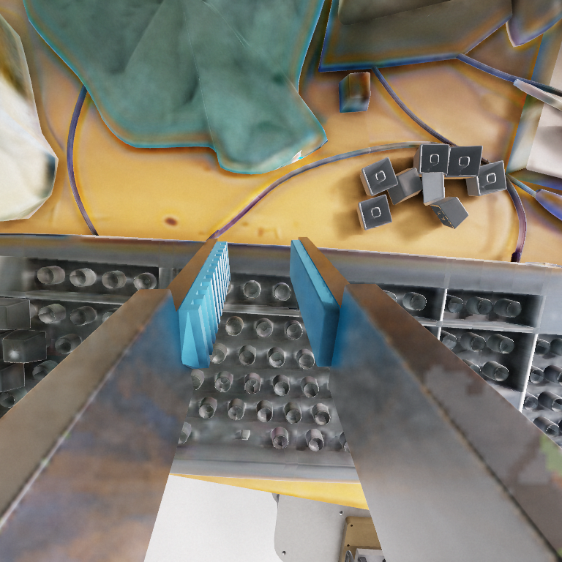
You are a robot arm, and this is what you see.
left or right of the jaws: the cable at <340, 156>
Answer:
right
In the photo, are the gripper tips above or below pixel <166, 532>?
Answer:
above
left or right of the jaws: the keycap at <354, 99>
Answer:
right
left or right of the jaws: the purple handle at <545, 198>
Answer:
right
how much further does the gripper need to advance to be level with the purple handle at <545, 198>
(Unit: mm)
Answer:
approx. 64 mm
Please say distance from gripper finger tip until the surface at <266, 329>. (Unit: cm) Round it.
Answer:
approx. 7 cm
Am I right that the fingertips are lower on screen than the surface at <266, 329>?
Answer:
no
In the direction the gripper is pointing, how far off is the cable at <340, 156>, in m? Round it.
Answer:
approx. 0.08 m
